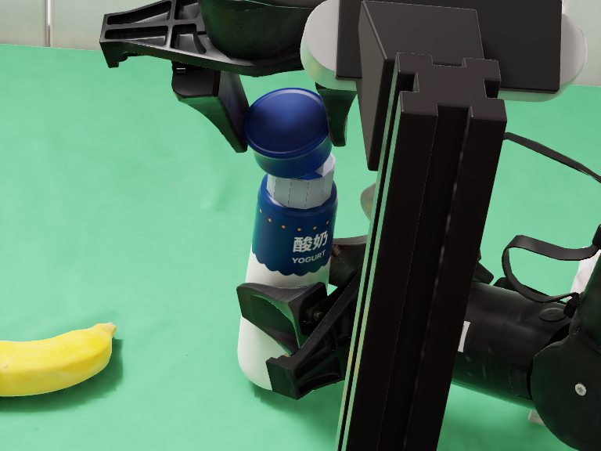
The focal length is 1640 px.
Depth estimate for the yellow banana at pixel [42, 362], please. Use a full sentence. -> The camera sees the yellow banana at pixel [42, 362] at a depth of 97.8 cm.
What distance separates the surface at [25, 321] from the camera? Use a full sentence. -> In this image, the depth of the surface at [25, 321] is roughly 104.9 cm.
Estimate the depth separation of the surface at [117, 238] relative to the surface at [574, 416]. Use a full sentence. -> Taking the surface at [574, 416] as the reference, the surface at [117, 238] is farther away by 31.6 cm.
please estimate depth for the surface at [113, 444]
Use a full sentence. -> The camera is separated from the surface at [113, 444] by 97.5 cm.
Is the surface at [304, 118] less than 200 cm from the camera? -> Yes.
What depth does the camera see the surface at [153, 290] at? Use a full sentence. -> Seen from the camera, the surface at [153, 290] lies at a depth of 108.3 cm.
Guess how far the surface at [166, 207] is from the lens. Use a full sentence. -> Relative to the camera, the surface at [166, 207] sits at a depth of 115.2 cm.
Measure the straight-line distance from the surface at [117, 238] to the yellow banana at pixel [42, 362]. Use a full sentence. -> The yellow banana at pixel [42, 362] lies at a distance from the surface at [117, 238] of about 16.2 cm.
